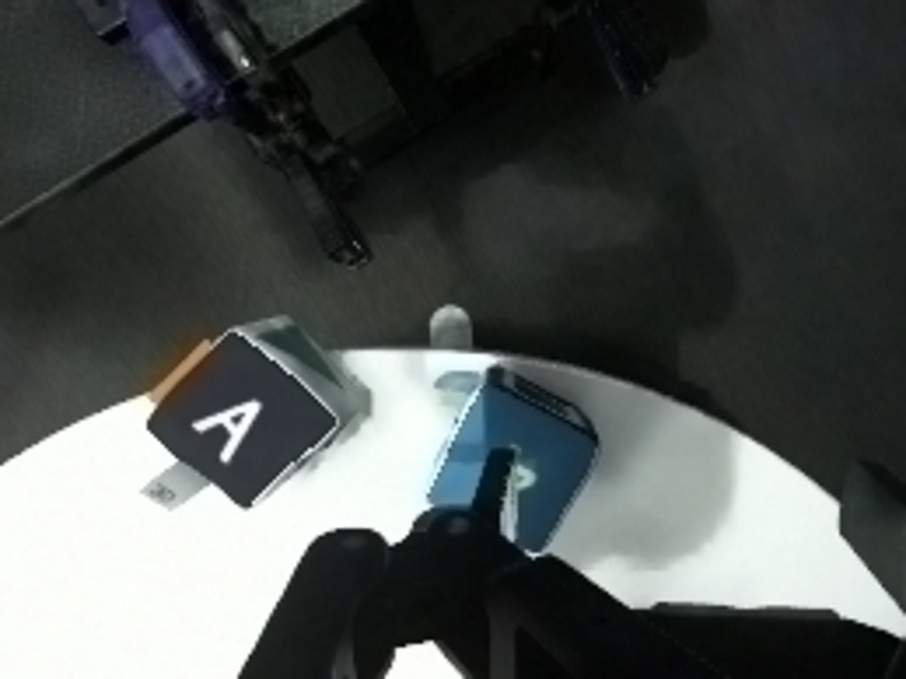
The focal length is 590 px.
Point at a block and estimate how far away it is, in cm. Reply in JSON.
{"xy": [288, 400], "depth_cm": 31.9}
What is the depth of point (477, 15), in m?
1.030
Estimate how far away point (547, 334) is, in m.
1.142
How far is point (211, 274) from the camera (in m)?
1.083
